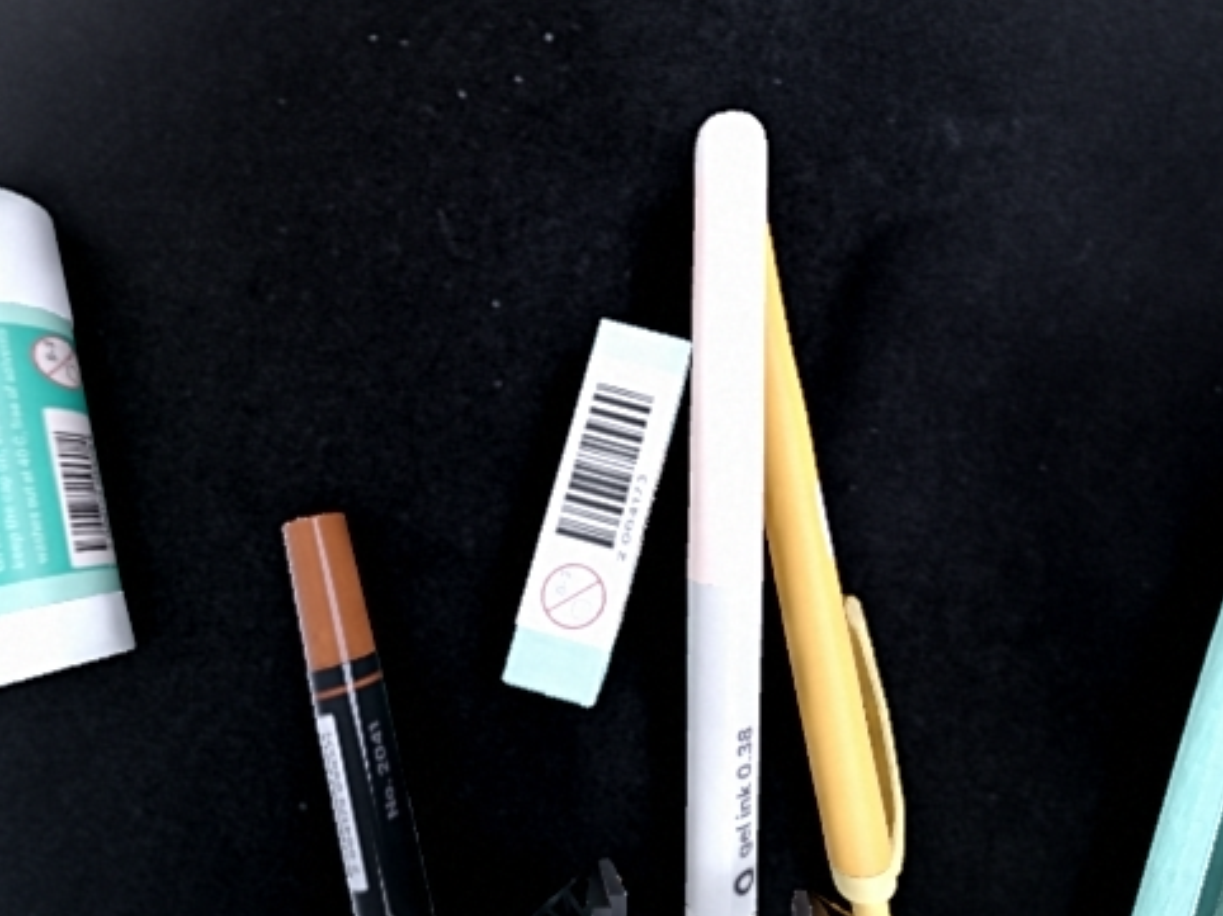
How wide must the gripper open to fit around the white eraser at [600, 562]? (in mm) Close to 16mm.
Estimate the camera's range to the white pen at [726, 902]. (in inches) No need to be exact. Looks like 3in.
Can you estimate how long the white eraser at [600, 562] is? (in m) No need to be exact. Maybe 0.06m.
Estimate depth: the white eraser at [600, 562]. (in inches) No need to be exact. Roughly 3in.
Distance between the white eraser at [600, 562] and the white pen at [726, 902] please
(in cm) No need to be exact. Close to 6cm.
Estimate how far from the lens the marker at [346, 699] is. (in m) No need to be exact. About 0.09m from the camera.
